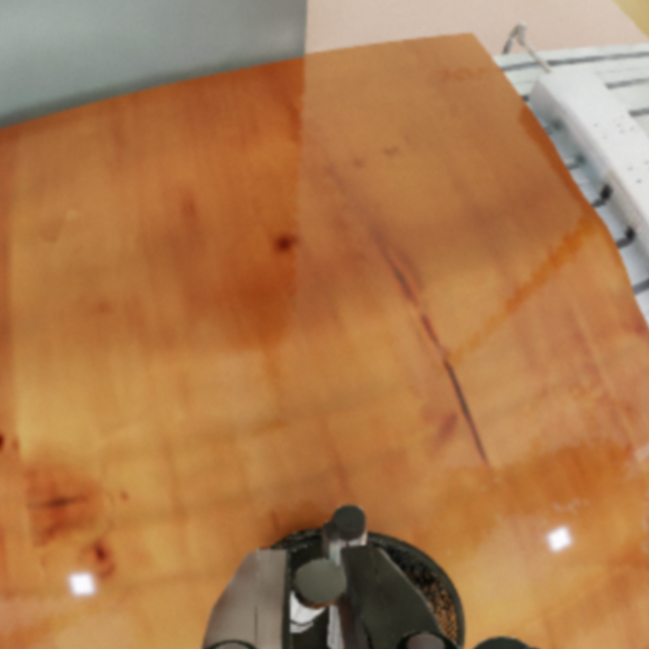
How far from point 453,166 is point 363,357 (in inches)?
6.59

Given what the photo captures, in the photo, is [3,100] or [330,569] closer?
[330,569]

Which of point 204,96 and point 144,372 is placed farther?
point 204,96

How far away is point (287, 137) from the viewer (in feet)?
1.189

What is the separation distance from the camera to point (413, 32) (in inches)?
19.88

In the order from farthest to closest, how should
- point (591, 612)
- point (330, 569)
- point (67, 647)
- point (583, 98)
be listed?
point (583, 98) > point (591, 612) > point (67, 647) > point (330, 569)

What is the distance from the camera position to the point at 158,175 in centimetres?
34.2

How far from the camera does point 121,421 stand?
283 millimetres

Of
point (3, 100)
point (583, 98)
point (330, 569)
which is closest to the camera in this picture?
point (330, 569)

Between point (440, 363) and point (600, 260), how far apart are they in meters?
0.159

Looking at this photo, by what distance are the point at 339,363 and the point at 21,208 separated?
0.851 feet

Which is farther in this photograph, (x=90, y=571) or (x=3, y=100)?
(x=3, y=100)

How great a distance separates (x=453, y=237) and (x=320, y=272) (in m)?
0.099

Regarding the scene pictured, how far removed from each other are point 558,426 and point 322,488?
155mm

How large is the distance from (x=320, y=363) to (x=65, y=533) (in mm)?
187

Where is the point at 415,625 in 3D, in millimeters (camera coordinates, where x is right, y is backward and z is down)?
(18, -82, 56)

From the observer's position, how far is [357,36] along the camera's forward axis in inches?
19.47

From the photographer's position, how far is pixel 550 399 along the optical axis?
30.8 cm

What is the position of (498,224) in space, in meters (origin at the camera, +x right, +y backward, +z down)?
(0.129, -0.350, -0.069)

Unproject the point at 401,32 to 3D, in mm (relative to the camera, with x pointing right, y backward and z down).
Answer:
(96, -503, -330)

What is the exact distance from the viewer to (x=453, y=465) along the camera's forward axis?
0.291 m

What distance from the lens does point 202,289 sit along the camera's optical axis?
1.036 feet

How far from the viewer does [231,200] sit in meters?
0.340
